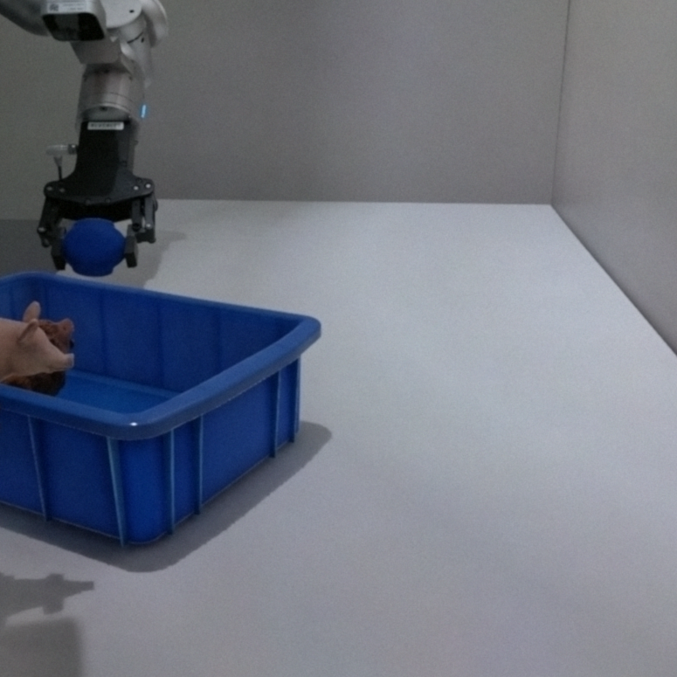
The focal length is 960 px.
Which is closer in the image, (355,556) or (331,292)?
(355,556)

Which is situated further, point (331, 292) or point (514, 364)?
point (331, 292)

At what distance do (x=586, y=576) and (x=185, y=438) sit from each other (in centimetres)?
20.6

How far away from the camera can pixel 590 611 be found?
425 mm

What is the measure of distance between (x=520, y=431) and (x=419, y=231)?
54.5cm

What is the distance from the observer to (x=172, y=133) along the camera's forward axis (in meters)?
1.250

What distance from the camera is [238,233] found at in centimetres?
110.1

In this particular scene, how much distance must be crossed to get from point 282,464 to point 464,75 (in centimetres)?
79.1

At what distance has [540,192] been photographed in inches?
49.70

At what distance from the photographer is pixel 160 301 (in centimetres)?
62.8

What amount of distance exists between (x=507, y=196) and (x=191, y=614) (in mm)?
941

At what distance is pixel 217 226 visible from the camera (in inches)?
44.61

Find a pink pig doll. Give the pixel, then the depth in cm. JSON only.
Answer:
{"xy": [12, 355], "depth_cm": 40.5}

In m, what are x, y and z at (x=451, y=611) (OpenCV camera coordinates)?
(0.050, 0.121, 0.425)

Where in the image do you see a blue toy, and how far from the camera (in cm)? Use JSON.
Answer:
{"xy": [94, 244], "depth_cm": 76.5}

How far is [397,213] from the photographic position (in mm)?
1209

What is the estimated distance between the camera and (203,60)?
47.88 inches

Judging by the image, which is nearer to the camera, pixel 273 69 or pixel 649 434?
pixel 649 434

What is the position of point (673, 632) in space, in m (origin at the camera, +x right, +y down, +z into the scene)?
(0.145, 0.127, 0.411)
